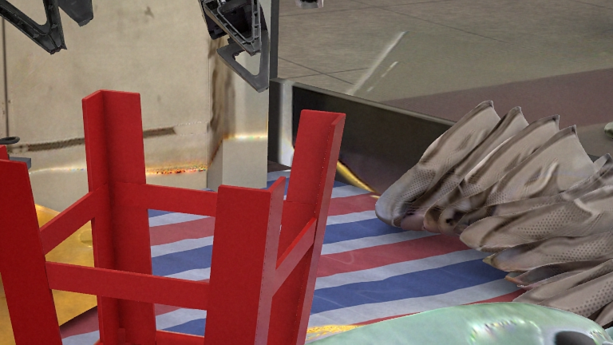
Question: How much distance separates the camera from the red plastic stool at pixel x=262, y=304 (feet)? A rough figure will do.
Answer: 4

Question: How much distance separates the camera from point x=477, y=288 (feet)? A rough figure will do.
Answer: 6

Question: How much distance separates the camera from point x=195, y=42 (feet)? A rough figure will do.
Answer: 7

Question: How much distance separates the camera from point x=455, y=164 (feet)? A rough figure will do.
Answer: 6

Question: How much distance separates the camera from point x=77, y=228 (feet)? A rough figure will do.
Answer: 4

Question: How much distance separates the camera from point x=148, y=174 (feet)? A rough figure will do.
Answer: 7

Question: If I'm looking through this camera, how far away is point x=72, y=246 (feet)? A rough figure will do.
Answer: 6

